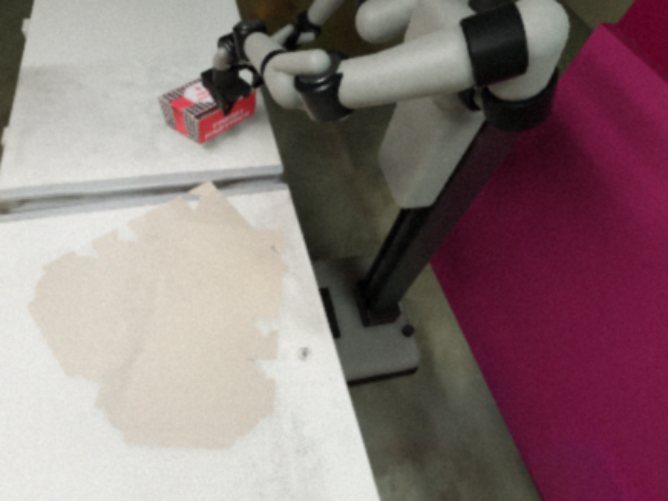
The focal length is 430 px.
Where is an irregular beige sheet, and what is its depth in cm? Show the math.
Position in the image: (225, 278)
Endpoints: (180, 447), (200, 223)
Apparent size = sqrt((200 - 180)^2 + (447 - 223)^2) = 225 px
Real size: about 43.1 cm
Distance from the camera = focal length * real size / apparent size = 430 * 43.1 / 225 = 82.4 cm
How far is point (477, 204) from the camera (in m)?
1.615
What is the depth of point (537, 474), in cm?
149.5
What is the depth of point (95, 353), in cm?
74.9
